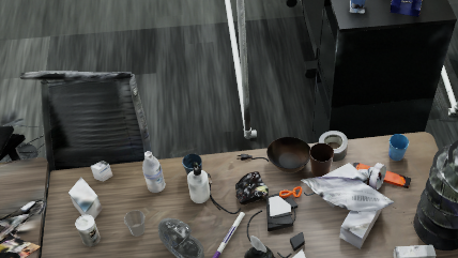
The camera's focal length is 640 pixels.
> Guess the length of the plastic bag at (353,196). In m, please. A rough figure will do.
0.3 m.
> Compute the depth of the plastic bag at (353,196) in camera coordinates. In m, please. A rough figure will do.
2.3 m.
